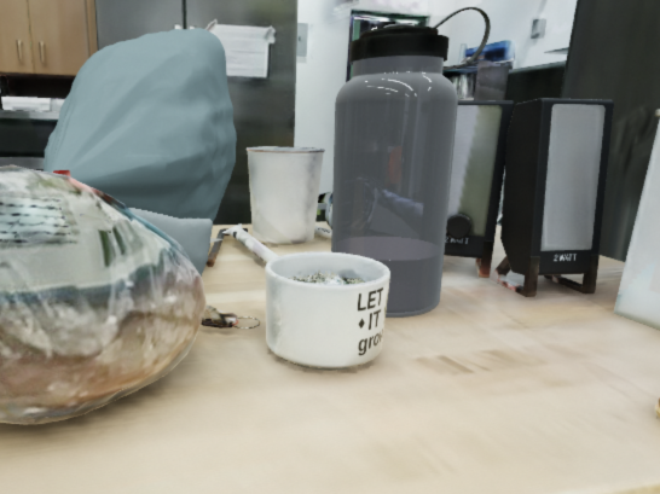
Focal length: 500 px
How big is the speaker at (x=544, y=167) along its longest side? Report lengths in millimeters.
149 millimeters
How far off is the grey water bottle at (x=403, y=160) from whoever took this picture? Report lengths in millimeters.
355 millimeters
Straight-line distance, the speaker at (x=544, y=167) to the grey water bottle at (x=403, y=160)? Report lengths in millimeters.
155 millimeters
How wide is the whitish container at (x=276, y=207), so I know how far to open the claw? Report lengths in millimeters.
84 millimeters
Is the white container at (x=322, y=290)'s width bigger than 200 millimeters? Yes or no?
No
